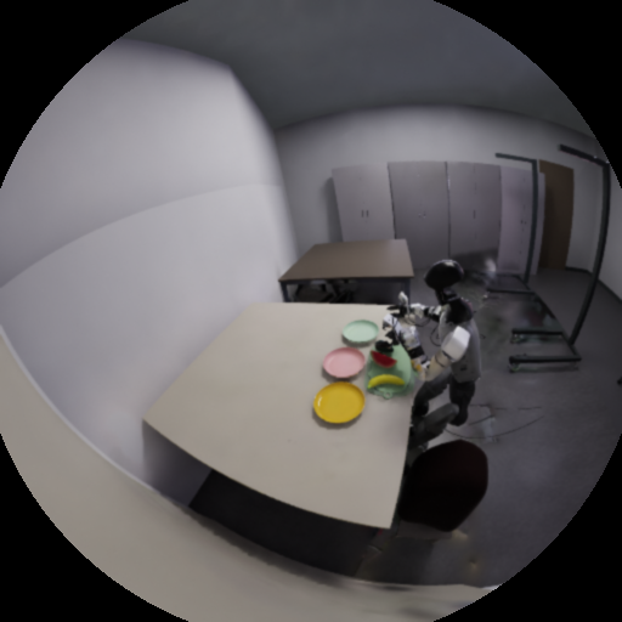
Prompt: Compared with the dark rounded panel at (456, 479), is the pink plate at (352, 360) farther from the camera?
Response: yes

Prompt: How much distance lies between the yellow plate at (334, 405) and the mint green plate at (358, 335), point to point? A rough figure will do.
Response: 45 cm

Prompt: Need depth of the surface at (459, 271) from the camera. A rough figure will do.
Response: 62 cm

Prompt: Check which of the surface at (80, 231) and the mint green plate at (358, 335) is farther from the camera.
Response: the mint green plate at (358, 335)

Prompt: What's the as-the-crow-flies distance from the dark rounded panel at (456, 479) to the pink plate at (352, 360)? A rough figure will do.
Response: 68 cm

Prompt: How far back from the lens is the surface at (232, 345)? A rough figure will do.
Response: 132 cm

